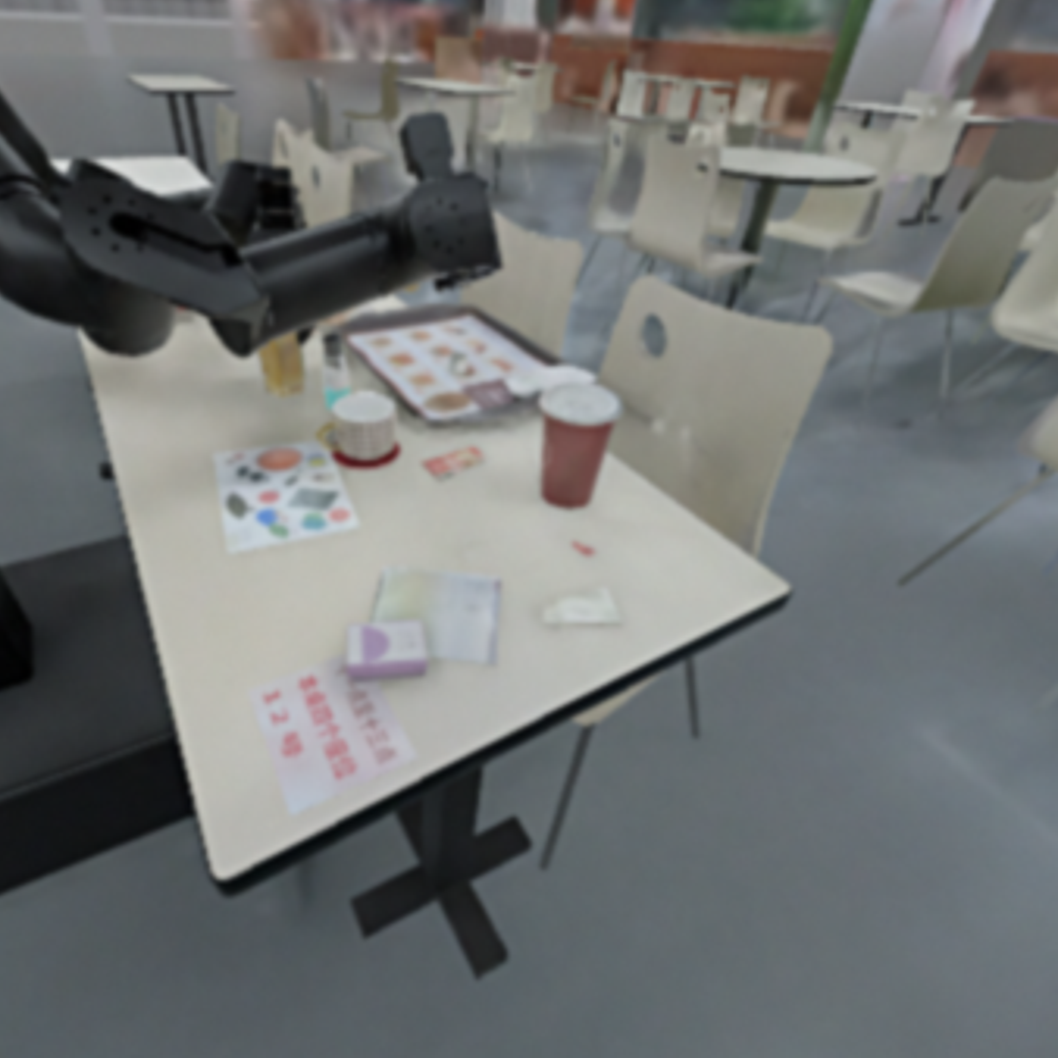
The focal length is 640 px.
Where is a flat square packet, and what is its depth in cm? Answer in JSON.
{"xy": [452, 621], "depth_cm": 60.5}
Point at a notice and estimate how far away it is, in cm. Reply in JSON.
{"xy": [345, 746], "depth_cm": 50.7}
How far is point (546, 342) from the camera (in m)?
1.327
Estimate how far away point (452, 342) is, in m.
1.120
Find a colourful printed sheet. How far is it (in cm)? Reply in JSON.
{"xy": [273, 511], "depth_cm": 74.0}
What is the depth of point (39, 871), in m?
1.028
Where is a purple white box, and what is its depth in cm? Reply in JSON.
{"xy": [402, 649], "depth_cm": 54.7}
